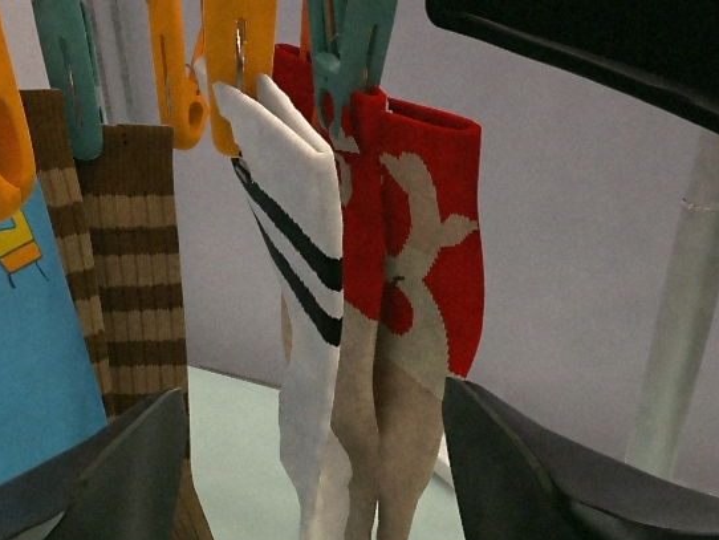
### On which side, left or right, of the fingers is the spot at pixel [462, 179]?
A) right B) left
A

### What distance along the pointing axis separates the jaws from the spot at pixel [325, 44]?
A) 0.12 metres B) 0.04 metres C) 0.07 metres D) 0.03 metres
A

### How far forward of the tool tip is the spot at pixel [462, 179], along the tool axis?
A) 0.07 metres B) 0.03 metres C) 0.04 metres D) 0.02 metres
A

